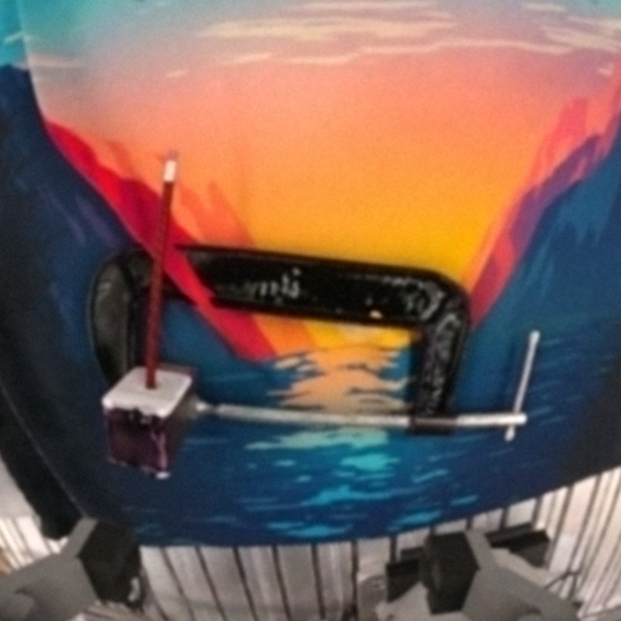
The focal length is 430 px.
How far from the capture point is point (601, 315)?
33.2 centimetres

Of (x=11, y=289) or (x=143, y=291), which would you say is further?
(x=11, y=289)

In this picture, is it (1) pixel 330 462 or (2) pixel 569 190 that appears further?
(1) pixel 330 462

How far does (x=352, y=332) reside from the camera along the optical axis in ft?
1.070

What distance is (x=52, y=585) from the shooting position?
0.248ft

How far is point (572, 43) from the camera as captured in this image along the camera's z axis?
0.266 m

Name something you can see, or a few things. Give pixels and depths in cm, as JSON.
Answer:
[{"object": "dark purple box", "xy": [136, 433], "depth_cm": 25.7}, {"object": "pencil", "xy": [160, 251], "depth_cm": 26.0}]

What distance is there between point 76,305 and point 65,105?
163 mm

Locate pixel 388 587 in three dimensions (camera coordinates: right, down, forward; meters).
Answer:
(0.074, 0.271, 0.354)

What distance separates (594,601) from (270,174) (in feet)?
2.484

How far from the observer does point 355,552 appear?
412mm

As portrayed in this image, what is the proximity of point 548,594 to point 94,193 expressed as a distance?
351 millimetres

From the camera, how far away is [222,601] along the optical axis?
42.1cm

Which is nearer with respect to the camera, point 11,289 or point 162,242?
point 162,242

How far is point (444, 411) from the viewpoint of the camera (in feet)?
1.069

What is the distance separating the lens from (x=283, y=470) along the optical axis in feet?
1.193

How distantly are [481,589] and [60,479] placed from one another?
400mm

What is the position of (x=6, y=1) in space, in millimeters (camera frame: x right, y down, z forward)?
(-283, -270, 246)
